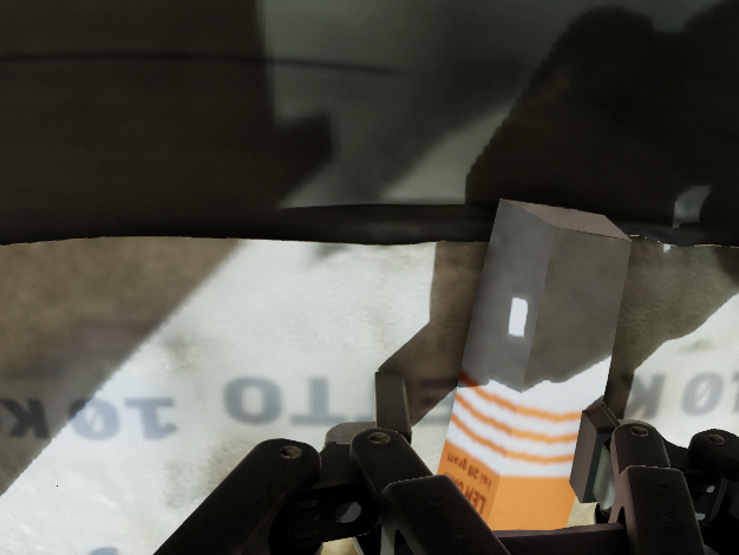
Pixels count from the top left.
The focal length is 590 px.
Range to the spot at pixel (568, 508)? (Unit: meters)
0.15 meters.
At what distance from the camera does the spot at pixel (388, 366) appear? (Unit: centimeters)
16 centimeters.
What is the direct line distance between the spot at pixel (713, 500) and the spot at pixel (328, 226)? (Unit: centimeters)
12 centimeters.
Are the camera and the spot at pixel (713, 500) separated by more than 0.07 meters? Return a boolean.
True
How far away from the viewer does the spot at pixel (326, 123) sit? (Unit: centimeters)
16 centimeters.
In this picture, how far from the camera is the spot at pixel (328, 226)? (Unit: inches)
7 inches.
